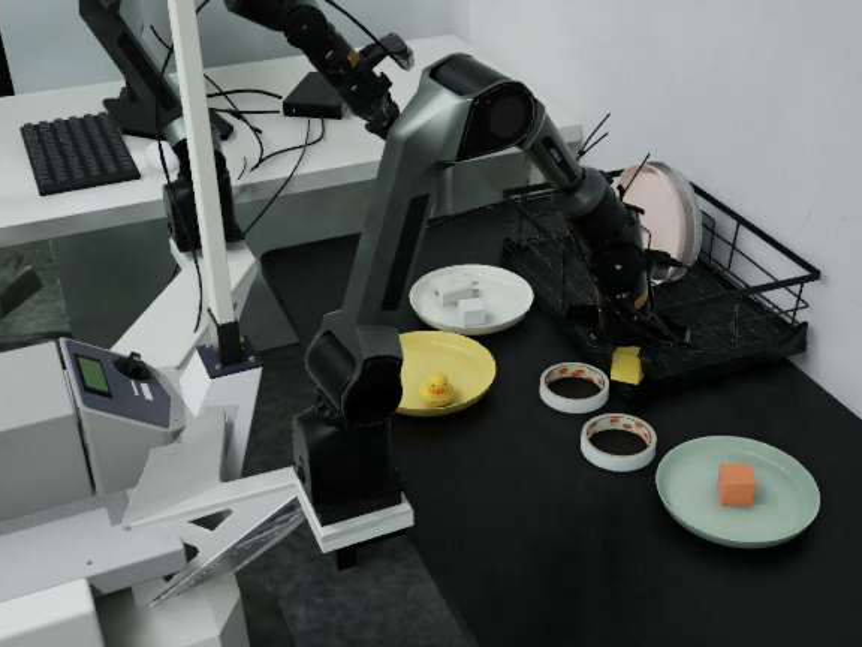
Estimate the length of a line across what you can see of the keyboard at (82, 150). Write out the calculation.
Real size ≈ 15.7 cm
Edges: (30, 160), (125, 143)
Apparent size = √((125 - 30)² + (160 - 143)²) = 97 px
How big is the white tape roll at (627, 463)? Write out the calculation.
Real size ≈ 9.3 cm
Edges: (580, 442), (656, 442)
Apparent size = 656 - 580 = 76 px
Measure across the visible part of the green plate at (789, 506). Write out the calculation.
Real size ≈ 18.4 cm
Edges: (657, 472), (817, 512)
Apparent size = √((817 - 657)² + (512 - 472)²) = 165 px
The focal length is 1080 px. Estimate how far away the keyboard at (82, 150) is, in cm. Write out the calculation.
Depth = focal length · real size / apparent size = 1080 · 15.7 / 97 = 174.8 cm
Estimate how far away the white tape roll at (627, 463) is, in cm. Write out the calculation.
Depth = focal length · real size / apparent size = 1080 · 9.3 / 76 = 132.2 cm
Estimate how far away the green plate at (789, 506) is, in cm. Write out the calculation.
Depth = focal length · real size / apparent size = 1080 · 18.4 / 165 = 120.4 cm
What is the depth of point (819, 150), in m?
1.426
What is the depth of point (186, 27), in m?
1.086
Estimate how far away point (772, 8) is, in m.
1.448
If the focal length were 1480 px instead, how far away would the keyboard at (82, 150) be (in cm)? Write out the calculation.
Depth = focal length · real size / apparent size = 1480 · 15.7 / 97 = 239.5 cm
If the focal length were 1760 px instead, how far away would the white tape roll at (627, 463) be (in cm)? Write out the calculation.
Depth = focal length · real size / apparent size = 1760 · 9.3 / 76 = 215.4 cm
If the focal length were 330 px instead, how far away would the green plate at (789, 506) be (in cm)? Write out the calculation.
Depth = focal length · real size / apparent size = 330 · 18.4 / 165 = 36.8 cm
